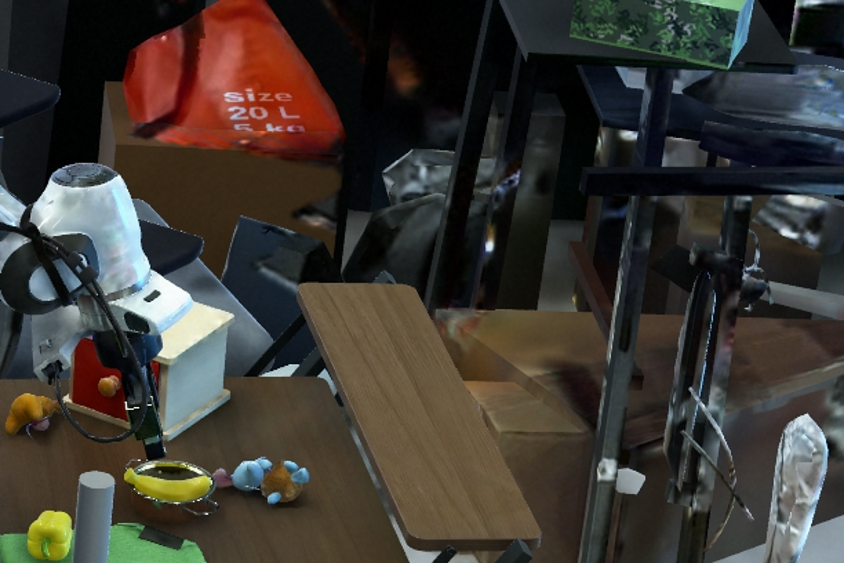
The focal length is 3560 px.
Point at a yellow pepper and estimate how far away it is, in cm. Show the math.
Position in the image: (44, 529)
Edges: (27, 535), (71, 535)
Size in pixels = 71 - 27 = 44 px
Real size: about 4.7 cm
Distance from the camera = focal length * real size / size in pixels = 3560 * 4.7 / 44 = 380.3 cm
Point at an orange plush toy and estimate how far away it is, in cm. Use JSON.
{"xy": [28, 402], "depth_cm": 415.2}
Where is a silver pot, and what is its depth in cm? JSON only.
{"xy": [145, 501], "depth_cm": 401.7}
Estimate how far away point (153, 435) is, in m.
3.956
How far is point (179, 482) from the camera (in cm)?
405.2
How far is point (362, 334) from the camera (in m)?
4.227
